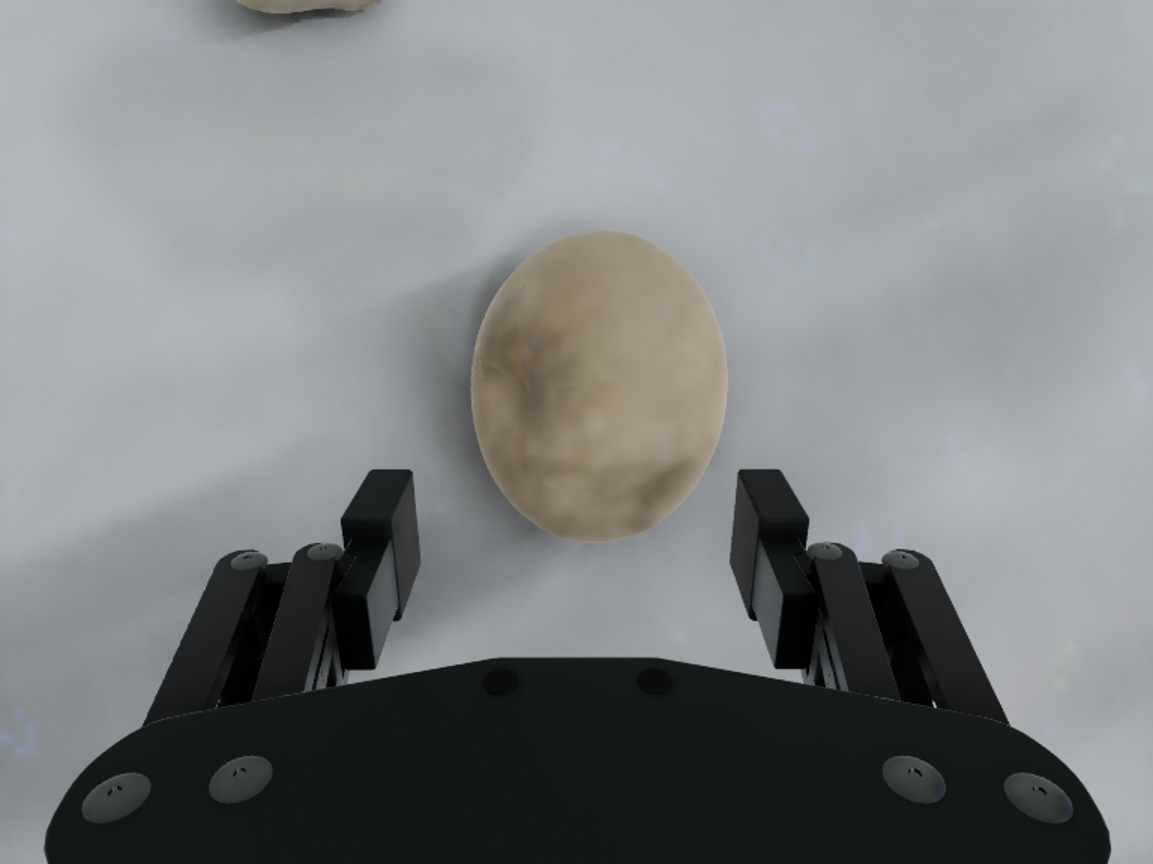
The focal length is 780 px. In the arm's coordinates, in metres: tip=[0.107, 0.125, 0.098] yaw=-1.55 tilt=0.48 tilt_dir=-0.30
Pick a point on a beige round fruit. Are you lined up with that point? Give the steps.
Beige round fruit: pixel (641, 411)
Going straight down, the gripper lands at: (559, 518)
Offset right in the picture ≈ 0.012 m
Offset up in the picture ≈ 0.020 m
Picture right, in the arm's axes = (cos(yaw), sin(yaw)) = (cos(-1.55), sin(-1.55)) = (0.021, -1.000)
Picture up, in the arm's axes = (-sin(yaw), cos(yaw)) = (1.000, 0.021)
Move = offset right * picture right + offset up * picture up = 0.012 * (0.021, -1.000) + 0.020 * (1.000, 0.021) = (0.020, -0.012) m
New position = tip + move = (0.107, 0.125) + (0.020, -0.012) = (0.127, 0.113) m
Distance to move = sqrt(0.020^2 + (-0.012)^2) = 0.023 m
Lined up (within 0.02 m)? 0.023 >= 0.02, so no
